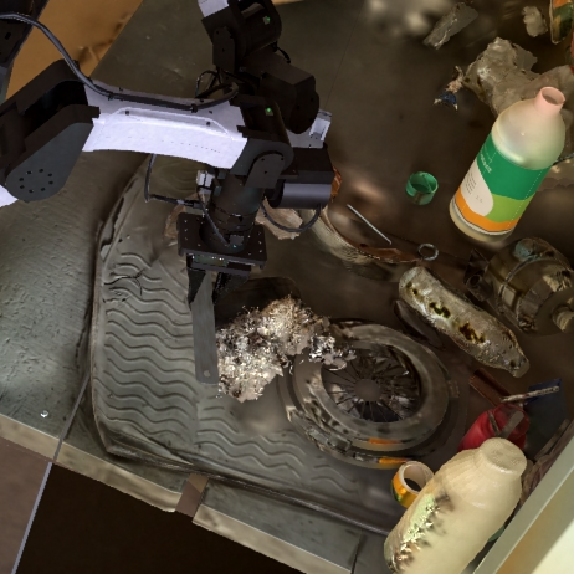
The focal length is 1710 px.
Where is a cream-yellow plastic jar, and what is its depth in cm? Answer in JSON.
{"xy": [467, 508], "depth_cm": 182.7}
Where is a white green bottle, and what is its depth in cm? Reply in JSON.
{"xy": [501, 208], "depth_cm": 231.7}
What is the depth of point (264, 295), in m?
2.170
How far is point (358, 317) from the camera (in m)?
2.213
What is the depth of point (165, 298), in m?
2.136
